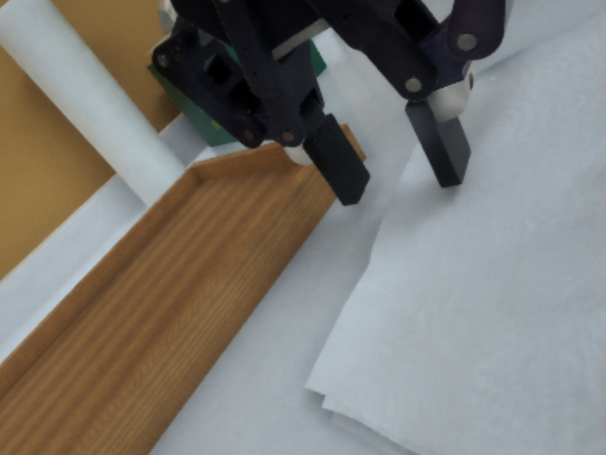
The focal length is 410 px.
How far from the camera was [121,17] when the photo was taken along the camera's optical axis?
1.464 feet

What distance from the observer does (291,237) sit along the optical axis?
0.212 m

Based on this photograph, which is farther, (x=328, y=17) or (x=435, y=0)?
(x=435, y=0)

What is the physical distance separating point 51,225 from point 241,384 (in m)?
0.364

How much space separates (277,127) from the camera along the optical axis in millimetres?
168

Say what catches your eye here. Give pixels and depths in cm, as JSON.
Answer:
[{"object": "white paper roll", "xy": [118, 140], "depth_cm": 37.6}]

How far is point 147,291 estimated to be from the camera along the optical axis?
0.263 metres

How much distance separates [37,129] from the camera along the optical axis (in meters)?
0.402

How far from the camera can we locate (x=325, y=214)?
0.228 metres

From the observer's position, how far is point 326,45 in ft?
1.728

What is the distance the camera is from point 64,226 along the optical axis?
41.2 centimetres

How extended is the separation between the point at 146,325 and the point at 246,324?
0.250ft

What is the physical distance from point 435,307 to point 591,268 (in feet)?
0.132

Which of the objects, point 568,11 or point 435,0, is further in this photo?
point 435,0

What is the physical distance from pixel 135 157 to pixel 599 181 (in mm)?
361

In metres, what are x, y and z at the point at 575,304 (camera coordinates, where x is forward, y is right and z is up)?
(0.110, 0.067, -0.020)

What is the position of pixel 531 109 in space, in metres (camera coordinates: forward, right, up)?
(0.185, 0.092, 0.048)

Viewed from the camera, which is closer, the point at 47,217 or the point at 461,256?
the point at 461,256
